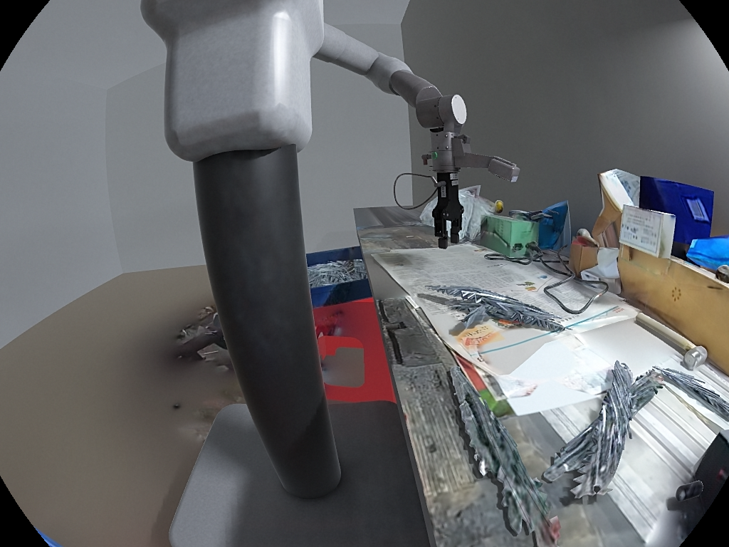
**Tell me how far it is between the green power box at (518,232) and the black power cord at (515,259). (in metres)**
0.094 meters

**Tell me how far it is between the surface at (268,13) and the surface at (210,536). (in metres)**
0.774 meters

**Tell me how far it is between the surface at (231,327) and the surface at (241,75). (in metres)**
0.273 meters

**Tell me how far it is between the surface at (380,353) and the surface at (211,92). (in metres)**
0.853 meters

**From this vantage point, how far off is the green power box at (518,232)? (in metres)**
0.638 meters

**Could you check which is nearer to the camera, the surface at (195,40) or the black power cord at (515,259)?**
the surface at (195,40)

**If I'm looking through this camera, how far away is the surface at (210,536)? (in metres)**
0.317 meters

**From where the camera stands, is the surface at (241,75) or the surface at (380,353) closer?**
the surface at (241,75)

